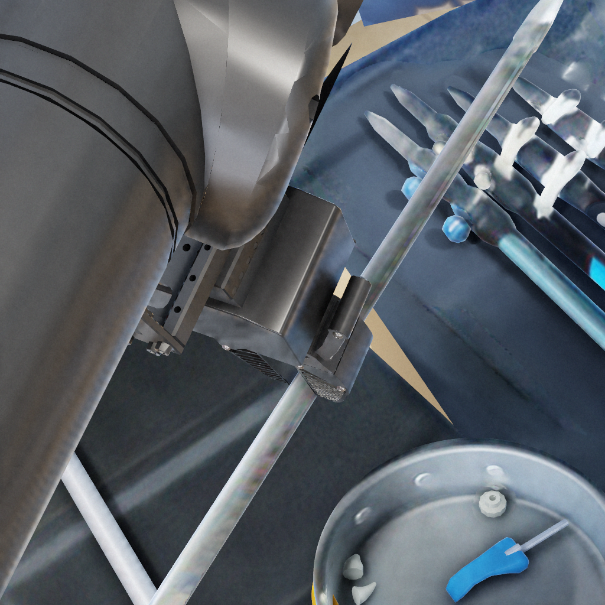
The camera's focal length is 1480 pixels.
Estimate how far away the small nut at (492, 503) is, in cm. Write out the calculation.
Real size ≈ 1.5 cm
Endpoints: (479, 503), (506, 503)
Size in pixels = 506 − 479 = 27 px
Distance = focal length × real size / size in pixels = 1480 × 1.5 / 27 = 82.2 cm
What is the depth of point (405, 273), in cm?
104.3
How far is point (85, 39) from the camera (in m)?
0.32
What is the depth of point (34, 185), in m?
0.30
